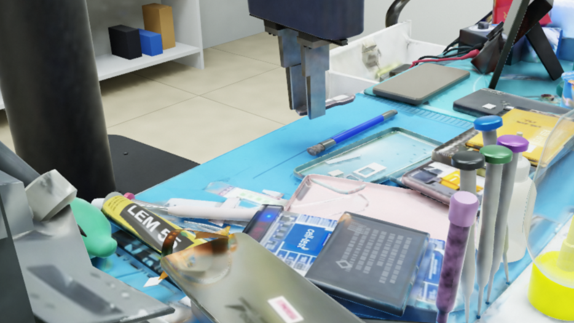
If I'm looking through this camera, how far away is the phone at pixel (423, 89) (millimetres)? 754 mm
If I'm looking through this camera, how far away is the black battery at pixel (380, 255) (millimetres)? 412 mm
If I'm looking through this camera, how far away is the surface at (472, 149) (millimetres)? 559 mm
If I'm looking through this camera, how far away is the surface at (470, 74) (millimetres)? 838 mm
